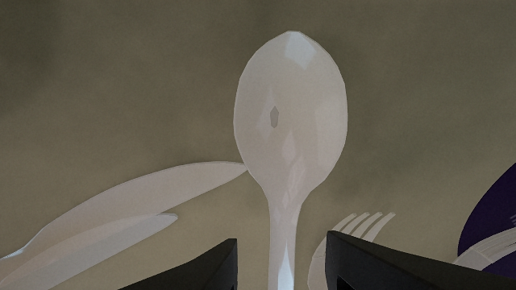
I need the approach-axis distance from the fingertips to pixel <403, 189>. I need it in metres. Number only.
0.025

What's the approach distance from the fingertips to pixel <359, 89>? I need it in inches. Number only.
0.3

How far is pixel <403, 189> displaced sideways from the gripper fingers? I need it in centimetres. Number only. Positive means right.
4.7

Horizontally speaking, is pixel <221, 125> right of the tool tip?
no

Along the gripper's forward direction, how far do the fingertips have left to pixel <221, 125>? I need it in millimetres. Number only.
7

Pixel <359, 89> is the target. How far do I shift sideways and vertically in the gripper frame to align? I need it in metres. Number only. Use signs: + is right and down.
[0.023, -0.049]

